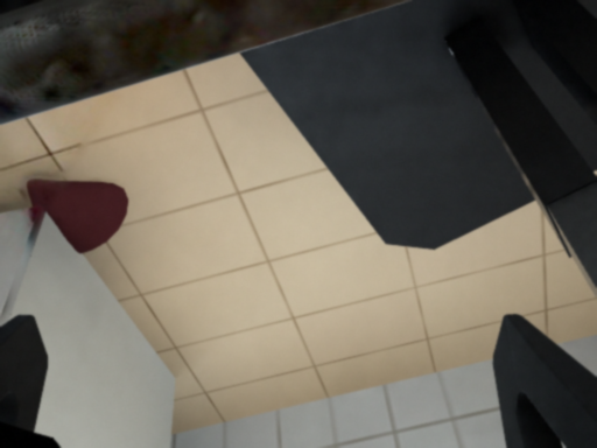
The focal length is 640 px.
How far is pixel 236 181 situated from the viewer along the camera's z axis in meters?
1.256

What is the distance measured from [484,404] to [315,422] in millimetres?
438

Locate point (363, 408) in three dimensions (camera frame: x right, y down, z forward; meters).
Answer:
(0.171, 0.487, 1.697)

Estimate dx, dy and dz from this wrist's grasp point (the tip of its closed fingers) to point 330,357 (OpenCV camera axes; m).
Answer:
(0.087, 0.317, 1.509)

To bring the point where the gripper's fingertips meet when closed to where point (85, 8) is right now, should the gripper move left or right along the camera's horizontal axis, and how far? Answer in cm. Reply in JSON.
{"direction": "left", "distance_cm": 5.4}

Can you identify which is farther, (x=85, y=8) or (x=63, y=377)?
(x=63, y=377)

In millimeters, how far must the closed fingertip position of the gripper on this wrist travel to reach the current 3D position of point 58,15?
116

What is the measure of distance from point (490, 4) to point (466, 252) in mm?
722

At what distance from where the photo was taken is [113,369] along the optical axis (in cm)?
133.4

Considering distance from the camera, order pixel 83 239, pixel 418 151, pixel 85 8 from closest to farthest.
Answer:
pixel 85 8 < pixel 418 151 < pixel 83 239

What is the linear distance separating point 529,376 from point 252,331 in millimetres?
1464

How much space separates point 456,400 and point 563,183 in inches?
46.58

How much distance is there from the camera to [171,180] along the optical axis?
124.2 cm

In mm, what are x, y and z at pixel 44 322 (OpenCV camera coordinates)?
(-448, 174, 1136)

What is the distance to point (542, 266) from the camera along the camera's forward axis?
148.6 cm

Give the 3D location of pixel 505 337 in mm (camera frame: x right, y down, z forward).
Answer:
(40, 22, 125)

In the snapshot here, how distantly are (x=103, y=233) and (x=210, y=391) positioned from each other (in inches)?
23.42

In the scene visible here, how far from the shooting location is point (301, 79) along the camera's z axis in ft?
2.823

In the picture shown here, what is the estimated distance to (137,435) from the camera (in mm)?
1352

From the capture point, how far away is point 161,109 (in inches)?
44.91

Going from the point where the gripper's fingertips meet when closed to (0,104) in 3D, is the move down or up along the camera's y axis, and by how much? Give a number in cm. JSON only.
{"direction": "up", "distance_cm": 5.8}

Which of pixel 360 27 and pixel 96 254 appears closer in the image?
pixel 360 27

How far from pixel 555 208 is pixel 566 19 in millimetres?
276

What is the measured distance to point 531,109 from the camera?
2.166ft

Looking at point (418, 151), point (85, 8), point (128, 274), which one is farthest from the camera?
point (128, 274)

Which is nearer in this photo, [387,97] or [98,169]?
[387,97]

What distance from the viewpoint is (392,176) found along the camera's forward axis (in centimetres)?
97.8
